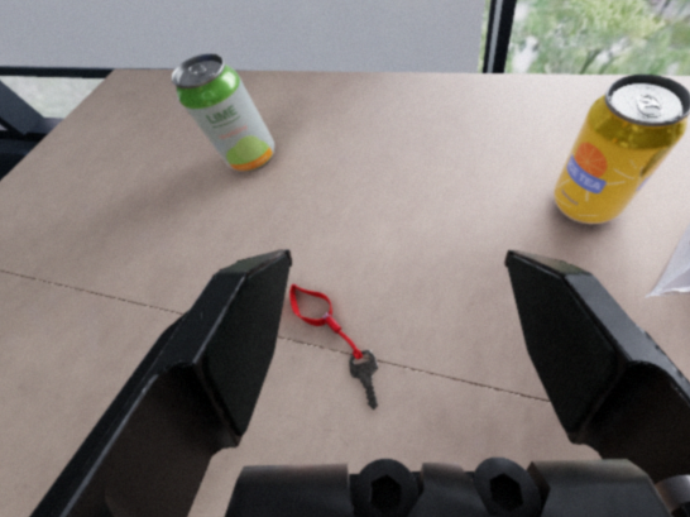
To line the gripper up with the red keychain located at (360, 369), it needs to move 2.7 cm to the left.
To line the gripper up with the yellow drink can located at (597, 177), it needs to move 16.7 cm to the right.
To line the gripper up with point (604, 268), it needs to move 19.3 cm to the right.
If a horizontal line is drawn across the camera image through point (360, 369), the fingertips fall above it.
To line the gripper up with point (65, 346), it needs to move 32.6 cm to the left.
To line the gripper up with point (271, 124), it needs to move 16.2 cm to the left.
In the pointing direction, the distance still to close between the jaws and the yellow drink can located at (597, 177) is 16.6 cm.
